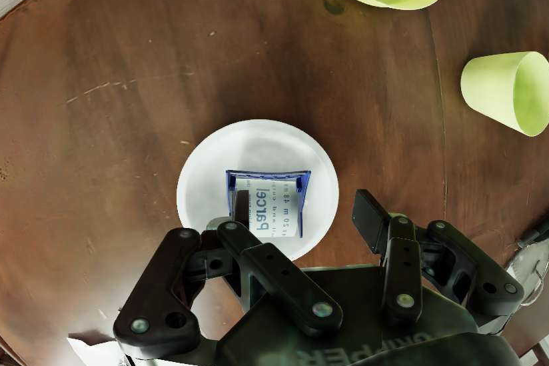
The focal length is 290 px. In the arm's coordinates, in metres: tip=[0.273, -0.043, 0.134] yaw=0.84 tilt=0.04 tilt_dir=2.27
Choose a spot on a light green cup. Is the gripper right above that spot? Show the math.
Light green cup: pixel (488, 84)
Going straight down, the gripper lands at: (281, 155)
Offset right in the image ≈ 0.179 m
Offset up in the image ≈ 0.084 m
Image right, in the arm's axes = (cos(yaw), sin(yaw)) = (cos(0.84), sin(0.84)) = (0.667, 0.745)
Image up, in the arm's axes = (-sin(yaw), cos(yaw)) = (-0.745, 0.667)
Move = offset right × image right + offset up × image up = 0.179 × (0.667, 0.745) + 0.084 × (-0.745, 0.667) = (0.057, 0.189) m
Target = tip + move = (0.273, -0.043) + (0.057, 0.189) = (0.330, 0.146) m
Length of the move = √(0.057² + 0.189²) = 0.197 m
Lined up (within 0.02 m)? 0.197 ≥ 0.02, so no
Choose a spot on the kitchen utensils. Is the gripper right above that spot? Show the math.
Kitchen utensils: pixel (540, 230)
Going straight down, the gripper lands at: (281, 155)
Offset right in the image ≈ 0.421 m
Offset up in the image ≈ -0.103 m
Image right, in the arm's axes = (cos(yaw), sin(yaw)) = (cos(0.84), sin(0.84)) = (0.667, 0.745)
Image up, in the arm's axes = (-sin(yaw), cos(yaw)) = (-0.745, 0.667)
Move = offset right × image right + offset up × image up = 0.421 × (0.667, 0.745) + (-0.103) × (-0.745, 0.667) = (0.358, 0.245) m
Target = tip + move = (0.273, -0.043) + (0.358, 0.245) = (0.631, 0.202) m
Length of the move = √(0.358² + 0.245²) = 0.434 m
Lined up (within 0.02 m)? 0.434 ≥ 0.02, so no
